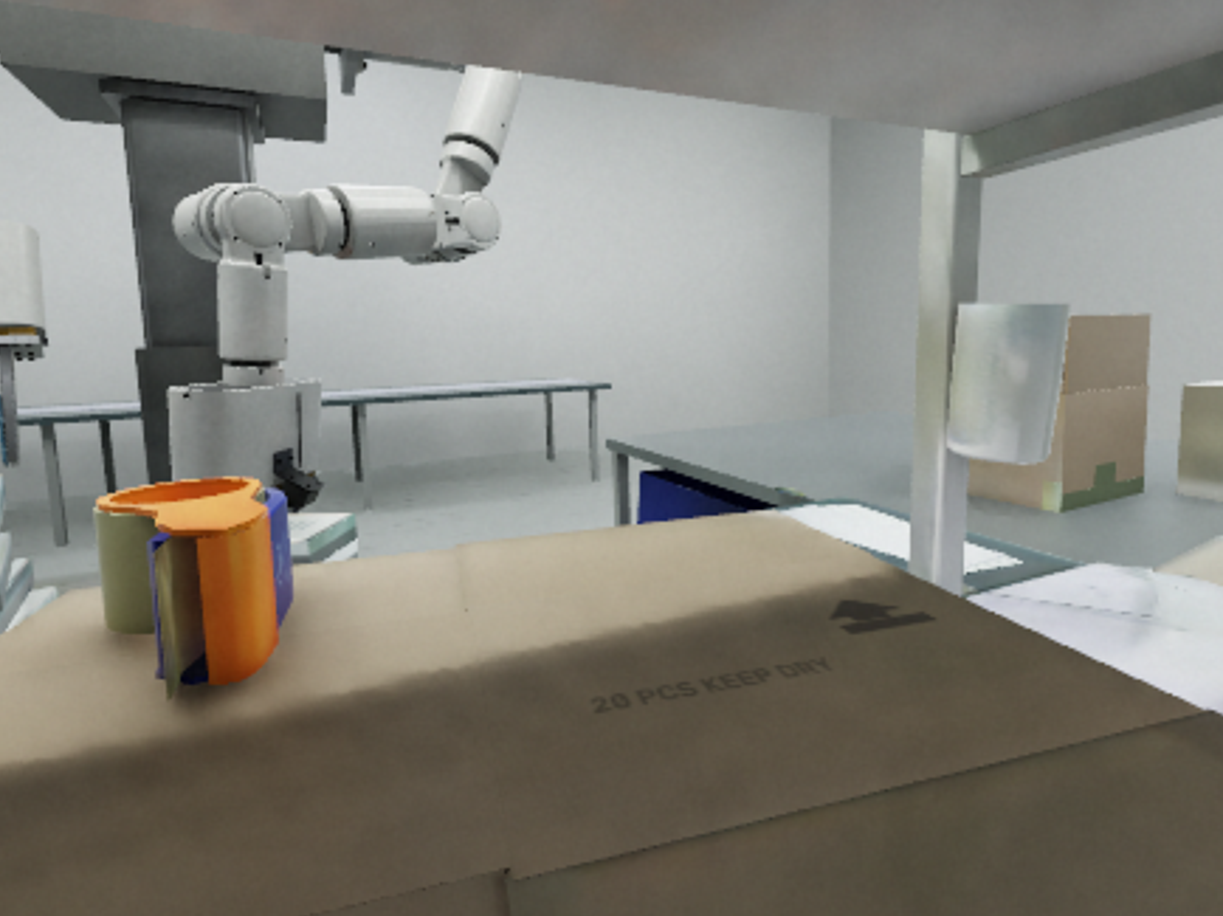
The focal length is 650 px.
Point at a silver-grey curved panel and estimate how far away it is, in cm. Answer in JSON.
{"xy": [1021, 362], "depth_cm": 49.2}
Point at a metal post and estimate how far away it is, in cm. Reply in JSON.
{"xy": [948, 252], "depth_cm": 53.8}
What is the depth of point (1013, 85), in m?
0.418
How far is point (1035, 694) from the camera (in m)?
0.231
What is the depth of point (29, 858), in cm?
17.0
